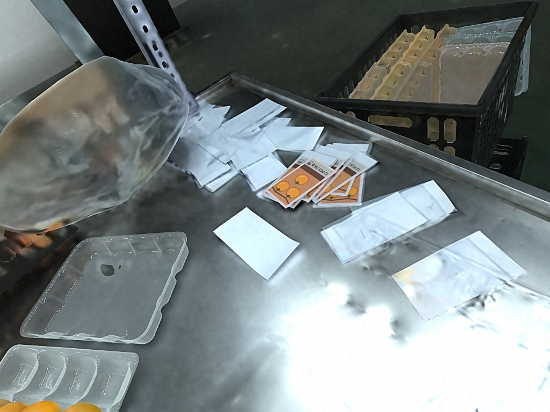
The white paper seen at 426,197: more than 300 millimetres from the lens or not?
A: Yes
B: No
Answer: A
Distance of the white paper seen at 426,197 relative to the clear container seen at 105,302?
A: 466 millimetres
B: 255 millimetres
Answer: A
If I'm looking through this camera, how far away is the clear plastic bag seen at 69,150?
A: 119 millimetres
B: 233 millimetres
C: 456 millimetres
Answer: C
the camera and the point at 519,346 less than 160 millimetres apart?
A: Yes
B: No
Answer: B
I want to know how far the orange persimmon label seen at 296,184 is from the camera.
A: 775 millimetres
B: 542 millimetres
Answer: B
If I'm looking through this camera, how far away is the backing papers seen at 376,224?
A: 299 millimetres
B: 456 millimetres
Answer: B
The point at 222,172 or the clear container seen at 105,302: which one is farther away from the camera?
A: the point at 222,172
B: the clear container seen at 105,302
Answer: A
